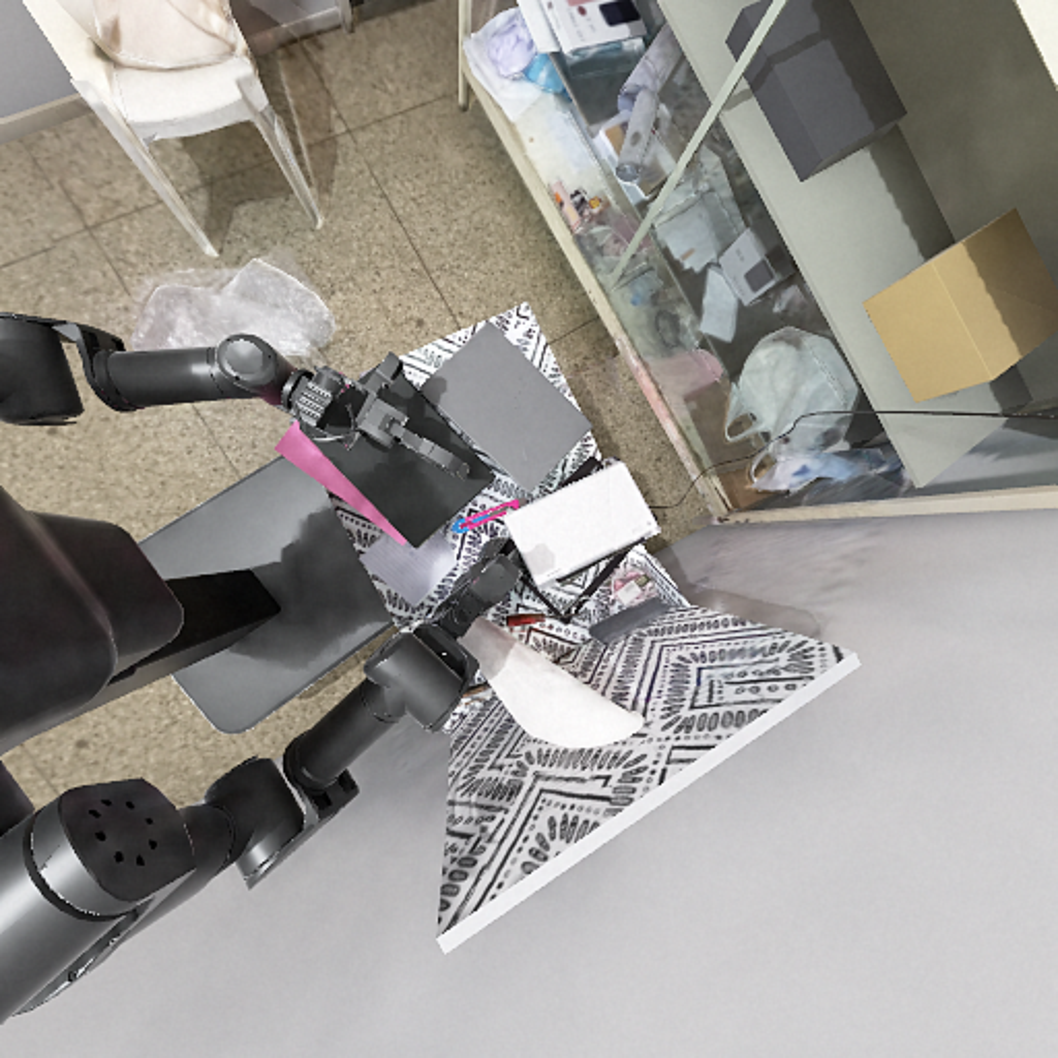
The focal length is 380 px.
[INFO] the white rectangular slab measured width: 186 mm.
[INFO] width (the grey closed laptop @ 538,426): 216 mm.
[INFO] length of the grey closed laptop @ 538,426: 324 mm.
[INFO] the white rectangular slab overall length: 310 mm.
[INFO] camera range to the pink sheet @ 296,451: 747 mm.
